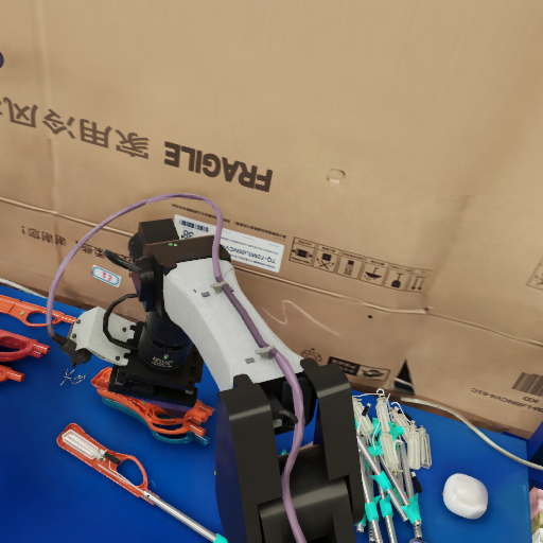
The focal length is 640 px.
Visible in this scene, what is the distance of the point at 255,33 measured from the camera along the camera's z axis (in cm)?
63.2

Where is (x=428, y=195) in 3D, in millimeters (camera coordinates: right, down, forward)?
(173, -83, 704)

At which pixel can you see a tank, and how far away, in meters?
(426, 461), 0.853 meters

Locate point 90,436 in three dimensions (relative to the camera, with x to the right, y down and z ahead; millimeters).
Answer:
(-231, 211, 817)

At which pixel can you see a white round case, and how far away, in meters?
[468, 494], 0.803 meters

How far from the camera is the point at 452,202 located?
0.71m

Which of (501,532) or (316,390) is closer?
(316,390)

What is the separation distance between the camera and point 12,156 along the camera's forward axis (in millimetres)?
814

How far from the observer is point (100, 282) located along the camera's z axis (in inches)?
36.93

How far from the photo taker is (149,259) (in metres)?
0.60

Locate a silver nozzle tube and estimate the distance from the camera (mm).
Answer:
(149, 496), 759 mm

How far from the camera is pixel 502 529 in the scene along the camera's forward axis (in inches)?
31.91

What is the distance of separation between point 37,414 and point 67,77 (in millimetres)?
423

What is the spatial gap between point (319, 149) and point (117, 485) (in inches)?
18.36

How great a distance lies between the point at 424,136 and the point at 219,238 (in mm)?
240

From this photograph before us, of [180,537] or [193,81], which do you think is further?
[180,537]

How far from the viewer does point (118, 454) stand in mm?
797

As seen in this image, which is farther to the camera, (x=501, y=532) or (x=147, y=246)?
(x=501, y=532)

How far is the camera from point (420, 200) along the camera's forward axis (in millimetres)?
711

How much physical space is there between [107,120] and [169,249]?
0.23 metres
